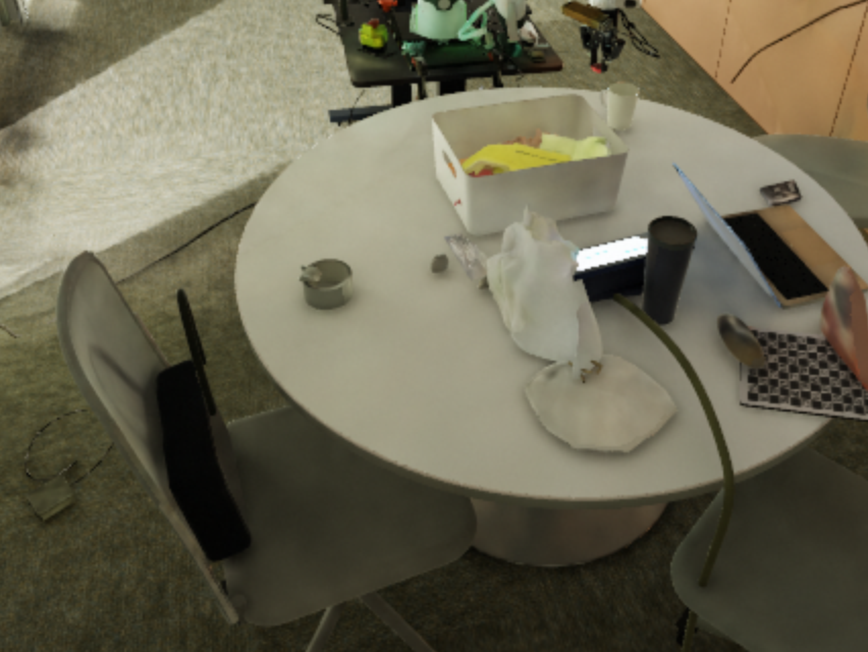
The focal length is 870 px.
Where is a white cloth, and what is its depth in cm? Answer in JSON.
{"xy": [543, 284], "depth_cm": 161.5}
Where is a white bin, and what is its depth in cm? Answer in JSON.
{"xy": [604, 182], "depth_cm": 193.5}
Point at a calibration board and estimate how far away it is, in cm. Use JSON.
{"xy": [785, 375], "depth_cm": 159.8}
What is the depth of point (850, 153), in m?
2.808
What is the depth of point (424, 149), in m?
2.168
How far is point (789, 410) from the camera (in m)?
1.532
